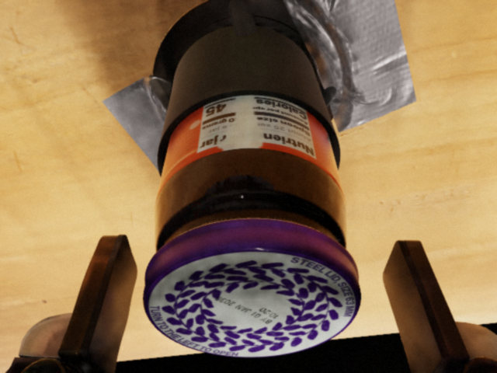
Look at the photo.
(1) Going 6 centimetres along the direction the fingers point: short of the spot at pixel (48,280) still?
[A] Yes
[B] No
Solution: A
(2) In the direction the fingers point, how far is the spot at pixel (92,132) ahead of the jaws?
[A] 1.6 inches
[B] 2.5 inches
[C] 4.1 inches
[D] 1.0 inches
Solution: C
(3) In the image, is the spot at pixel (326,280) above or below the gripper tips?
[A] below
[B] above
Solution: A
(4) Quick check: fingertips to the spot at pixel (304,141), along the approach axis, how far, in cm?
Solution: 1.5 centimetres
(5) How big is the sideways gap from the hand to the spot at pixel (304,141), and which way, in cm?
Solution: 1.6 centimetres right
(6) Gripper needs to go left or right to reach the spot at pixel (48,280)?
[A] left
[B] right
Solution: A
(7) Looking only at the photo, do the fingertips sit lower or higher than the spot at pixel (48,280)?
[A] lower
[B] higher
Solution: B
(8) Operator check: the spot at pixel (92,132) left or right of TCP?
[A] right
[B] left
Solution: B
